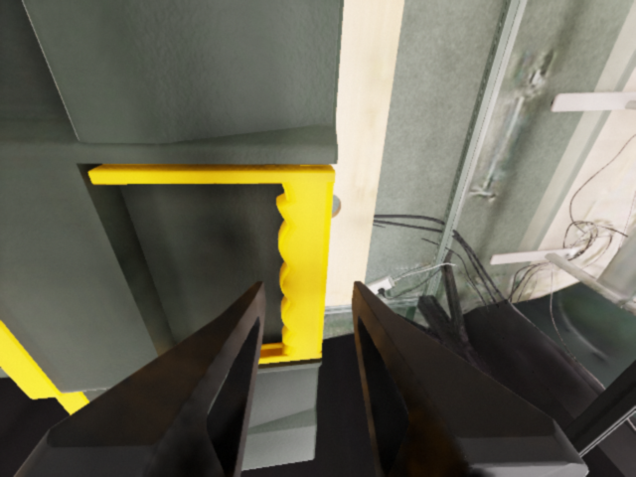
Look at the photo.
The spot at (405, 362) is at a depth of 6 cm.
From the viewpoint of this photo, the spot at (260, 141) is 9 cm away.
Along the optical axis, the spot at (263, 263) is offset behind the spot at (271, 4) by 6 cm.
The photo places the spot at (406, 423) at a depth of 9 cm.
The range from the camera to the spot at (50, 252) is 10 cm.
